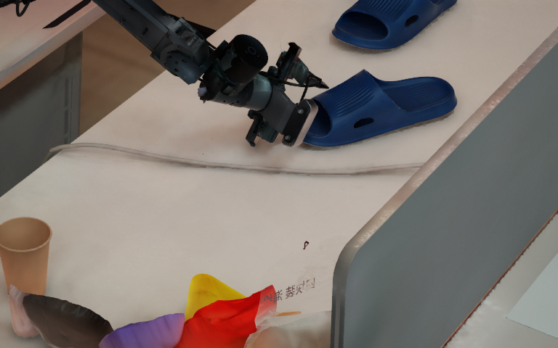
**Report the depth value at the grey cable at column 340, row 172. Give it in metres.**
roughly 2.72 m

**Along the viewing direction, how far away is the blue slipper at column 423, row 99? Give it in metres.**
roughly 2.85 m

**What's the range from the camera to the point at column 238, row 272? Give it in metres.**
roughly 2.52 m

